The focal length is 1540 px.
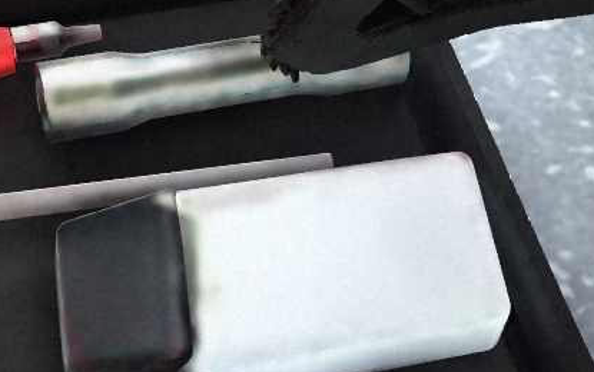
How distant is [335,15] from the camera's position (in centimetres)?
25.2

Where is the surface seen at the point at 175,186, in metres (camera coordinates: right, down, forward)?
(-0.022, 0.000, 0.277)

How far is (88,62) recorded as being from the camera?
28.5 cm

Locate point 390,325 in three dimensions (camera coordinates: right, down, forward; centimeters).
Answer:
(1.6, 2.4, 26.1)

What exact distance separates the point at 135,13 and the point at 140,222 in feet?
0.211

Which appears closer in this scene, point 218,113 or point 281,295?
point 281,295

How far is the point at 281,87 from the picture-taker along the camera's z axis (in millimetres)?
296

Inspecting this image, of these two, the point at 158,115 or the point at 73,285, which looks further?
the point at 158,115

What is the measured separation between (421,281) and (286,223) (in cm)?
2.5

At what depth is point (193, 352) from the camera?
25.4 centimetres

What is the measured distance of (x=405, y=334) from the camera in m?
0.262

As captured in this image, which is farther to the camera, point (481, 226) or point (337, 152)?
point (337, 152)

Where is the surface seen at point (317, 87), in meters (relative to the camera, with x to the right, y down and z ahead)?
(0.004, -0.019, 0.298)

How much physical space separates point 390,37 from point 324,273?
4.2 cm

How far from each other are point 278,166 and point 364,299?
0.033m

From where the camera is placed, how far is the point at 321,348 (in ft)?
0.848

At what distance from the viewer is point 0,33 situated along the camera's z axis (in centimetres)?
28.9

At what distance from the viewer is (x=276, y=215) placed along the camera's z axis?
271mm

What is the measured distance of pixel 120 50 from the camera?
0.306 metres
